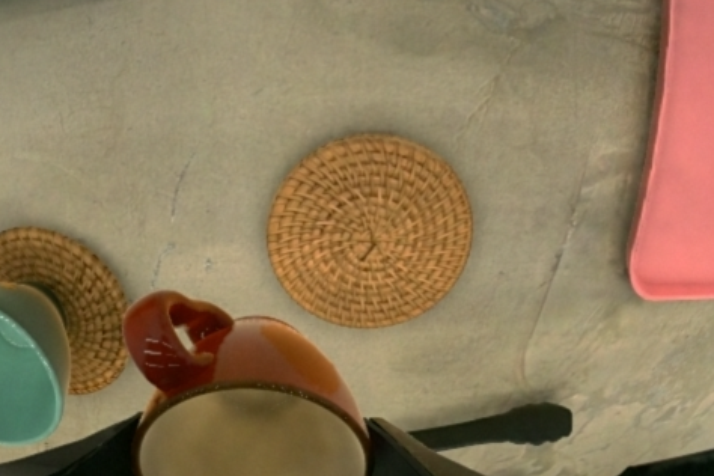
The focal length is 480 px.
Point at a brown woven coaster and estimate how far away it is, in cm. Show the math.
Pixel: (351, 246)
Opposite edges: (265, 231), (474, 231)
Size in the image = 474 - 265 = 209 px
True size: about 10.1 cm
Distance from the camera = focal length * true size / size in the image = 480 * 10.1 / 209 = 23.2 cm
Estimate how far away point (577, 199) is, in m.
0.225
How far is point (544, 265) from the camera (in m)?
0.242
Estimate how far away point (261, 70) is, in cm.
19.5
